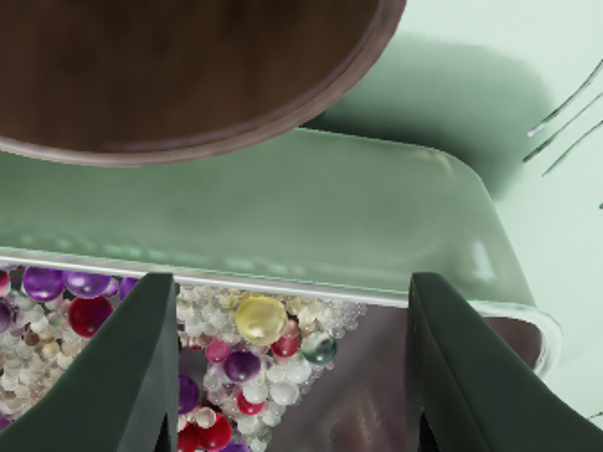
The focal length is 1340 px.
depth at the spot at column 447, row 80 (millimeters) = 261
more distant of the spot at column 141, row 40 / the spot at column 272, row 440 = spot at column 272, row 440
camera-to-spot at column 463, row 198 distance (millimeters) = 262
farther from lens, the spot at column 105, row 370 or the spot at column 398, row 245 = spot at column 398, row 245
